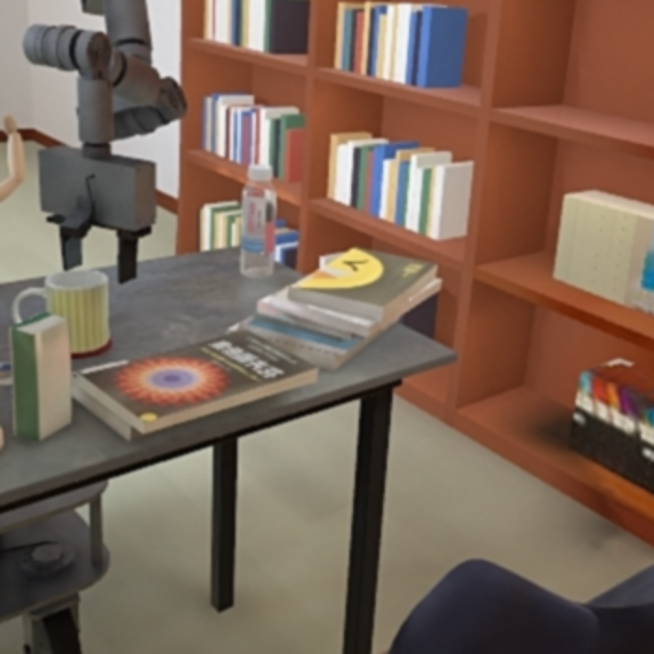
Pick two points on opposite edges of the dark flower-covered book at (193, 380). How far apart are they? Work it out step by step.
Physical size ≈ 24.6 cm
Edge pixels: (103, 404), (296, 355)
Apparent size = sqrt((296 - 103)^2 + (404 - 355)^2) = 199 px
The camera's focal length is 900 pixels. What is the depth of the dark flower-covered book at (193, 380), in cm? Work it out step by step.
Depth = focal length * physical size / apparent size = 900 * 24.6 / 199 = 111.3 cm
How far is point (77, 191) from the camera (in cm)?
115.4
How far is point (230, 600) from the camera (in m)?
1.83
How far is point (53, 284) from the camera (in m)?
1.23
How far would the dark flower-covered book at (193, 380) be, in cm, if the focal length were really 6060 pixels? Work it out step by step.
Depth = focal length * physical size / apparent size = 6060 * 24.6 / 199 = 749.1 cm
